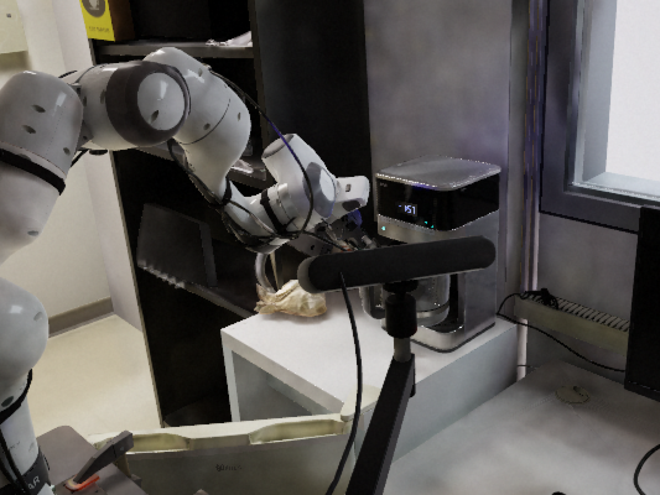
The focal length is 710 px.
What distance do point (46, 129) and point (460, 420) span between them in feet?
3.34

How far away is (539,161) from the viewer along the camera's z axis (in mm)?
1564

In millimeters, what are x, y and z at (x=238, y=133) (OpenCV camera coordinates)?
(-133, -166, 1025)

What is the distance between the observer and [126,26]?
205.6cm

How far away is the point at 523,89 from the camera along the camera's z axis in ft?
4.91

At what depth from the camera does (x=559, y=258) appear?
1.61 m

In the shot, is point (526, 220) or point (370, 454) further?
point (526, 220)

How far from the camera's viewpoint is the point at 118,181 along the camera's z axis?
2.33 meters

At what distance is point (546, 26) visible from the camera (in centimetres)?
145.7

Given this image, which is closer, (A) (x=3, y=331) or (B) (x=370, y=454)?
(B) (x=370, y=454)

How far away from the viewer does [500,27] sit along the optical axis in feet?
4.72

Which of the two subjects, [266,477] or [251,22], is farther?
[251,22]

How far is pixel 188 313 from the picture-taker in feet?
8.73

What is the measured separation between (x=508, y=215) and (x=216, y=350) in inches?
61.33

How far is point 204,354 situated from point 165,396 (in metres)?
0.21

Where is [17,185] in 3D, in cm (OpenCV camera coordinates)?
(-33.8, -6.8, 77.1)

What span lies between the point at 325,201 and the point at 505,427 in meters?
0.63

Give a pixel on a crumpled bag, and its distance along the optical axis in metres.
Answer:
[289, 293], 1.653 metres
